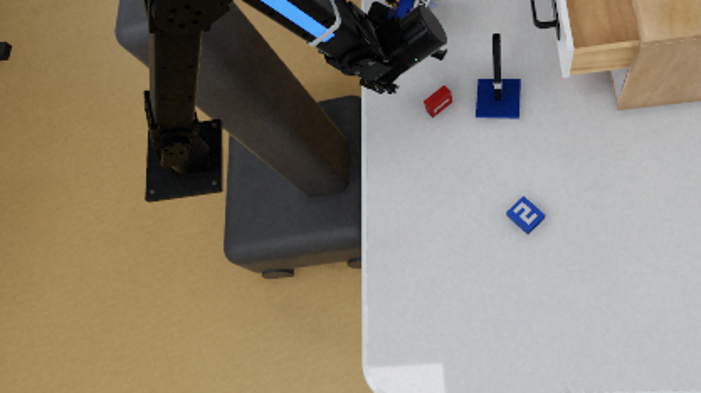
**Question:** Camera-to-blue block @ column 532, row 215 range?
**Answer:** Approximately 911 mm.

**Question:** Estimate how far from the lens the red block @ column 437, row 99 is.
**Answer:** Approximately 999 mm.

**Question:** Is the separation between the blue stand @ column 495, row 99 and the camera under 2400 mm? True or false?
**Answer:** True.

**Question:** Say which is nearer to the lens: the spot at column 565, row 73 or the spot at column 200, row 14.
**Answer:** The spot at column 200, row 14.

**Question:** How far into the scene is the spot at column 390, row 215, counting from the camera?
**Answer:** Approximately 994 mm.

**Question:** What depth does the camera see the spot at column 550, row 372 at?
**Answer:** Approximately 848 mm.

